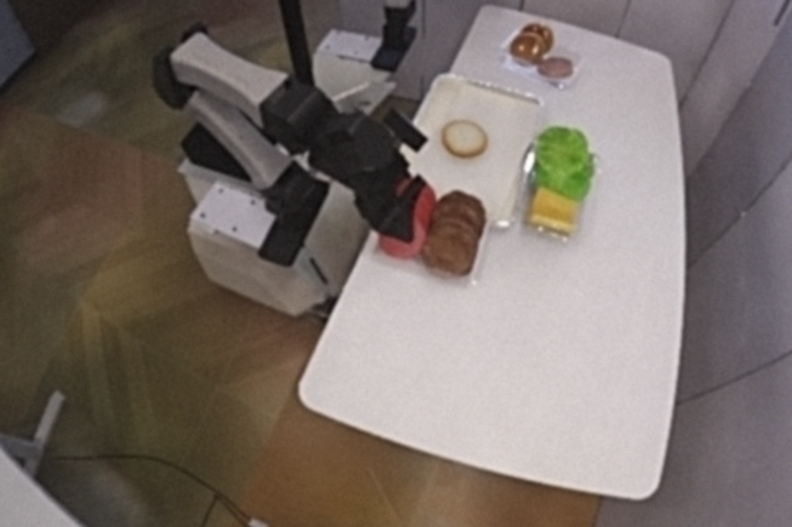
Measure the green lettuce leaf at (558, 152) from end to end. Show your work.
Physical size: about 10.2 cm
Edges: (536, 152), (588, 152)
Apparent size = 588 - 536 = 52 px
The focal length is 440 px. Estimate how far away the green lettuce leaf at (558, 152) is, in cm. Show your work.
Depth = focal length * physical size / apparent size = 440 * 10.2 / 52 = 86.3 cm
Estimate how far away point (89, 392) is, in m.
1.286
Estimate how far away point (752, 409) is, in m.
0.655
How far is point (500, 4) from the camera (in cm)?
160.1
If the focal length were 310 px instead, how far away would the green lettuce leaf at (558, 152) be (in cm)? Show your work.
Depth = focal length * physical size / apparent size = 310 * 10.2 / 52 = 60.8 cm
